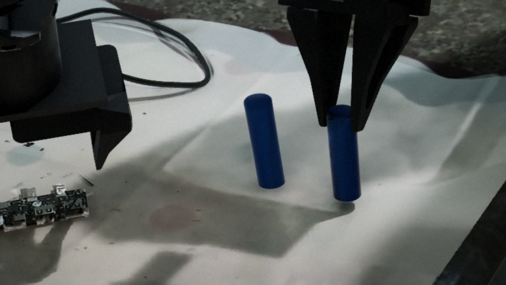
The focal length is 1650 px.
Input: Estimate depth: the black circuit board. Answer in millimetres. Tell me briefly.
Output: Estimated at 1067mm.
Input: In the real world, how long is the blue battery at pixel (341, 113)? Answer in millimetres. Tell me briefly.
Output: My estimate is 64mm.
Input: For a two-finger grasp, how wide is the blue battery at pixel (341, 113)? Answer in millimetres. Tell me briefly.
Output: Just about 18mm.
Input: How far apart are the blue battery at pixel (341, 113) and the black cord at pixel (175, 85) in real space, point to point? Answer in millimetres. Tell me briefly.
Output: Roughly 201mm.
